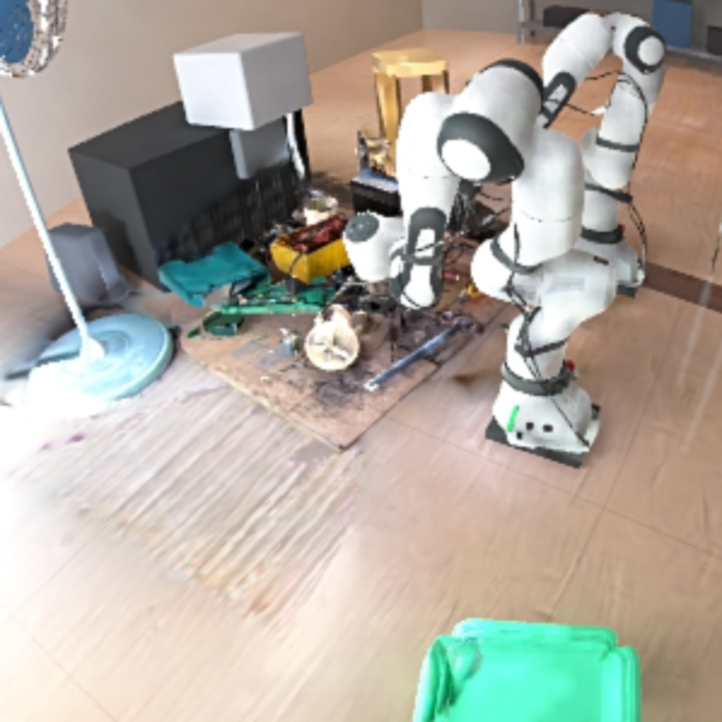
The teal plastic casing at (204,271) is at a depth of 163.4cm.
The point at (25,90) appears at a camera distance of 212.8cm.
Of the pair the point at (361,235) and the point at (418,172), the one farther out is the point at (361,235).
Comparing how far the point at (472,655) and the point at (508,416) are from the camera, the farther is the point at (508,416).
